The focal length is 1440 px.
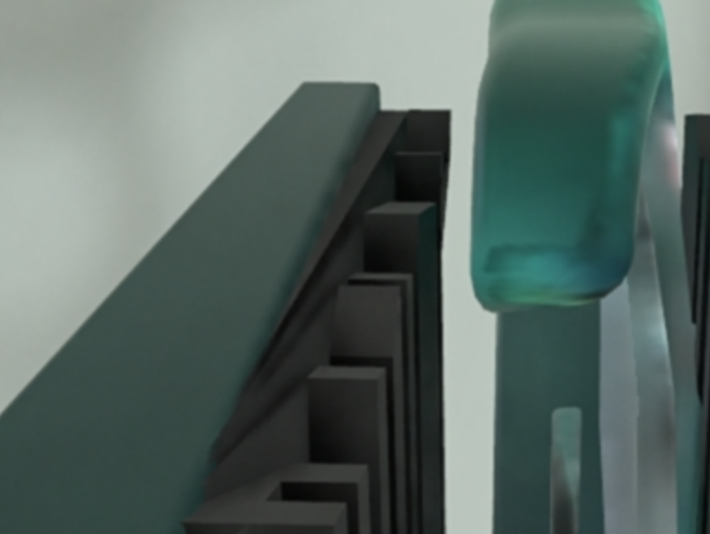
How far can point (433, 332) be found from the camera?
60 millimetres

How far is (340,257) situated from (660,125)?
0.034m

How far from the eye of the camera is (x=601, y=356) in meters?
0.065

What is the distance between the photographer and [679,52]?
0.764ft

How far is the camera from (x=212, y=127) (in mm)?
139

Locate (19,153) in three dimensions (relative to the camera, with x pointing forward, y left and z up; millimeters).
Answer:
(120, 27, 9)

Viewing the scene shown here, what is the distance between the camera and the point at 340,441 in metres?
0.042

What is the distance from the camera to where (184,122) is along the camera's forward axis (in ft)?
0.444

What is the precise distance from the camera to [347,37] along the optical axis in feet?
0.504

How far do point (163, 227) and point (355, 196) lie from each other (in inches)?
3.14

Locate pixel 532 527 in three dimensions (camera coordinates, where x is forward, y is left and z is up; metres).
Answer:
(0.060, -0.007, -0.011)

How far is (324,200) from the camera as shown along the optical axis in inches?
2.22

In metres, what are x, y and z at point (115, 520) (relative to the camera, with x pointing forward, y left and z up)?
(0.034, 0.005, -0.006)

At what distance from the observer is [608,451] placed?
0.183ft
